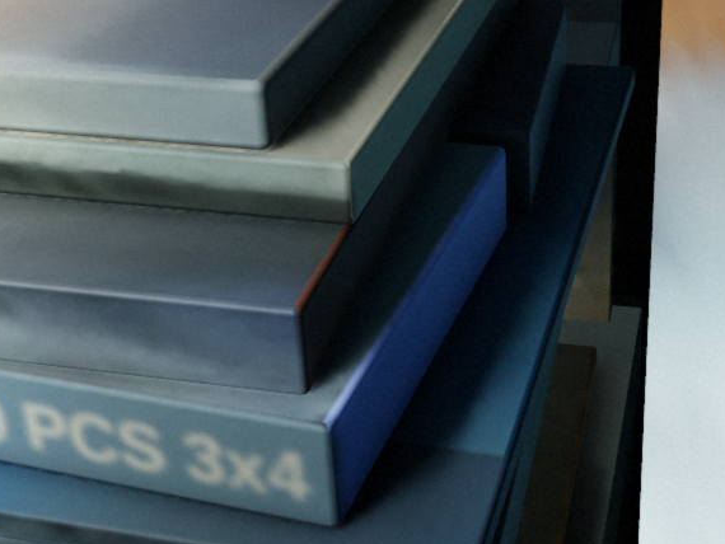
[request] Which is closer to where the photo was taken from, the dark rectangular block at (532, 40) or pixel (27, 285)?
[reply] pixel (27, 285)
[request] closer one? pixel (122, 519) / pixel (500, 355)
[reply] pixel (122, 519)
[request] Which is closer: pixel (553, 512), the flat grey rectangular slab at (78, 259)?
[reply] the flat grey rectangular slab at (78, 259)
[request] camera to pixel (415, 456) distance pls
I need it in millimetres.
[reply] 188 mm
[request] If you measured straight from pixel (27, 285) to pixel (500, 355) with a ruler, what would you get? I need it in millimetres.
[reply] 71 mm
[request] In this picture, how far from the camera is pixel (480, 519)? I need it in millimetres.
[reply] 176 mm
[request] Looking at this photo, what's the depth of pixel (360, 470)? I need it in millimetres.
[reply] 180 mm
